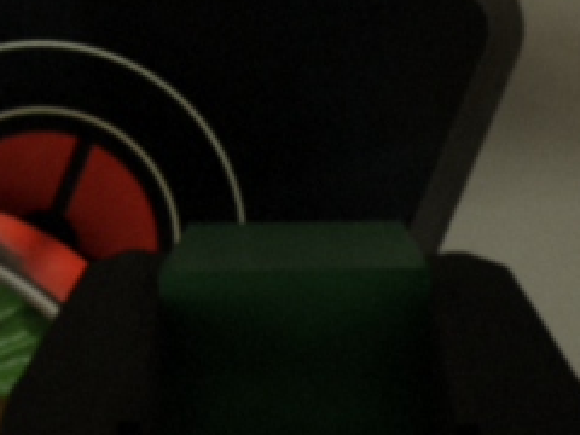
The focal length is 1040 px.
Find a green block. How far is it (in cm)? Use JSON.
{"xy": [298, 368], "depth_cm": 14.0}
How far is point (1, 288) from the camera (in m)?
0.207
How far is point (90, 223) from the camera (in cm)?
23.3
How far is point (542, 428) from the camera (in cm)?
11.8
